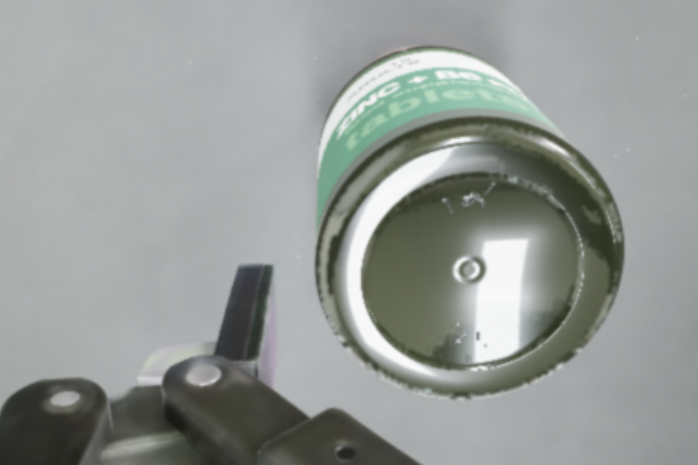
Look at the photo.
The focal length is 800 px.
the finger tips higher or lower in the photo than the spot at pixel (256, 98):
lower
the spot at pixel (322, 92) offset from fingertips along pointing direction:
10.9 cm
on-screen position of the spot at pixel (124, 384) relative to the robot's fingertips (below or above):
below
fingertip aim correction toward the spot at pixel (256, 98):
left: 5.5 cm, then up: 1.3 cm
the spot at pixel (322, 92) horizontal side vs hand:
left
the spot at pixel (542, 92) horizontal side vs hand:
right
